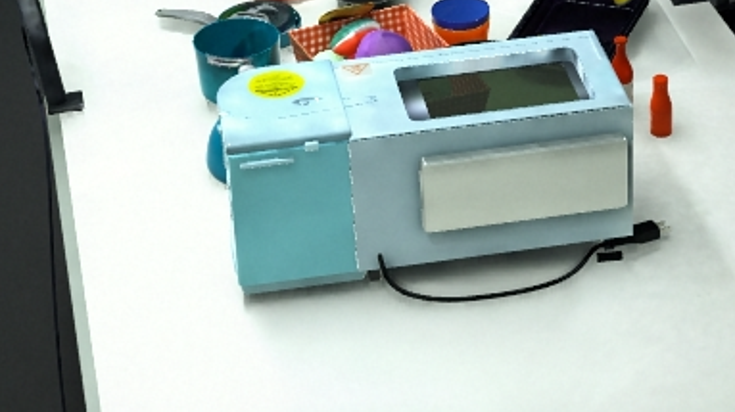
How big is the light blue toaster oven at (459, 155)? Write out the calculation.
True size ≈ 44.8 cm
Endpoints: (228, 185), (632, 134)
Size in pixels = √((632 − 228)² + (185 − 134)²) = 407 px
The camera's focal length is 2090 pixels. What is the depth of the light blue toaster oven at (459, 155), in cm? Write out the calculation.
Distance from the camera = focal length × true size / size in pixels = 2090 × 44.8 / 407 = 230.1 cm
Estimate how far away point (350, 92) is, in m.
2.350
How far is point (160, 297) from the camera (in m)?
2.371
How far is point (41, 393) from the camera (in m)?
3.428
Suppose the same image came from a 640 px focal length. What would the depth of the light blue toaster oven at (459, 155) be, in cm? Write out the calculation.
Distance from the camera = focal length × true size / size in pixels = 640 × 44.8 / 407 = 70.4 cm
